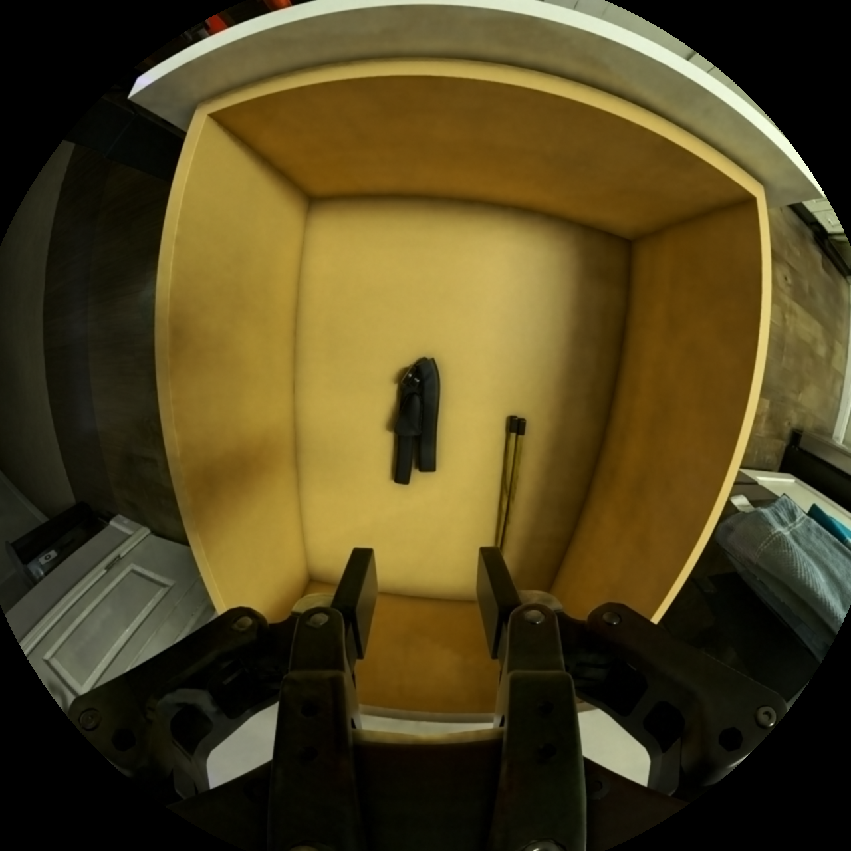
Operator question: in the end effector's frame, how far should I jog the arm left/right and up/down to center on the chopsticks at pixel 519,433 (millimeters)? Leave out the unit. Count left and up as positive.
-97, 18

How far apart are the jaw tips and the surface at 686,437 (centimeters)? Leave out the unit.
22.2

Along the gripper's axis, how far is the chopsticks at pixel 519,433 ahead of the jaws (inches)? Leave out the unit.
8.4

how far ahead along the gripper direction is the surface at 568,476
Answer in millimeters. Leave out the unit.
229

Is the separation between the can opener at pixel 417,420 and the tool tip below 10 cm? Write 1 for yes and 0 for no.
0

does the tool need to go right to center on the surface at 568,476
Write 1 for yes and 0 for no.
1

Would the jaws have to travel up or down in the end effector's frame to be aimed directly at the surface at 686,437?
up

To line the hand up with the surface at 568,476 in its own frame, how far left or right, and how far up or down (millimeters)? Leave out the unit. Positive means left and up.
-165, -35

